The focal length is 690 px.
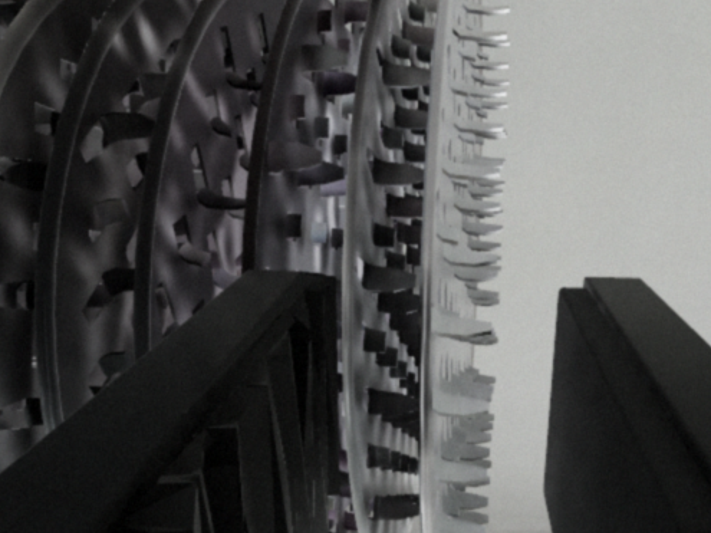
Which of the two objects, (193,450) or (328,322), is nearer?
(193,450)

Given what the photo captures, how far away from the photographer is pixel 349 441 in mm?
89

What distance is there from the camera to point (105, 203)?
0.095 meters

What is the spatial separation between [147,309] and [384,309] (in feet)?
0.122

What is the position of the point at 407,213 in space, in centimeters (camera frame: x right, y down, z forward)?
(0.9, -0.8, 11.2)

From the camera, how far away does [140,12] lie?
0.104 meters

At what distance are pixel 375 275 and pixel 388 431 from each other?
36 mm

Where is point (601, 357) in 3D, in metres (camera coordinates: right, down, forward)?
(0.020, 0.007, 0.054)

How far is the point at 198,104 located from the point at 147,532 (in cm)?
7.1

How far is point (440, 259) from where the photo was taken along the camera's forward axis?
0.280 feet

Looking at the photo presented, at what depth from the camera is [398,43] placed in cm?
11.2

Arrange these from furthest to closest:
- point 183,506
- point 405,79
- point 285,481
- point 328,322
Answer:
point 405,79, point 328,322, point 285,481, point 183,506

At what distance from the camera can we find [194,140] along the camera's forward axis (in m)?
0.095

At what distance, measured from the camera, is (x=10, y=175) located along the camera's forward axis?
0.113 m

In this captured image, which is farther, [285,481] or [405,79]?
[405,79]

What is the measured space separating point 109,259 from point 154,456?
0.201 ft

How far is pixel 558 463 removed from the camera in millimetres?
71
